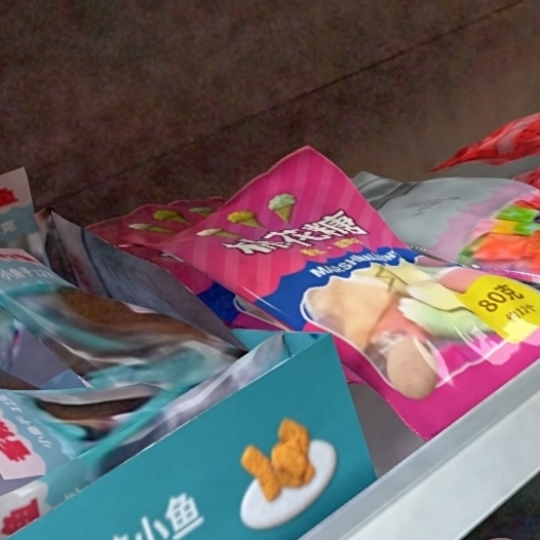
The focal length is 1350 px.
Find the distance between pixel <131, 529> and the camera. Answer in m. Reply in plain English.
Estimated at 0.51 m.

Depth to the snack packets at <155, 347>, please. Answer in m. Reply in plain English.
I'd say 0.60 m.

i need the depth for pixel <331, 406>
Answer in m. Reply in plain English.
It's 0.58 m away.

Report the depth value at pixel <454, 286>. Answer in m. Reply in plain English.
0.72 m or so.

Estimate the distance from the camera to pixel <181, 262>. Answer in m. Reply in plain English.
Its depth is about 0.75 m.

How far does pixel <2, 268> lie from the point of view of this shot? Answer in m. Reply in plain English.
About 0.60 m.

Is pixel <80, 331> or is pixel <488, 143> the farther one from the camera? Reply in plain English.
The farther one is pixel <488, 143>.

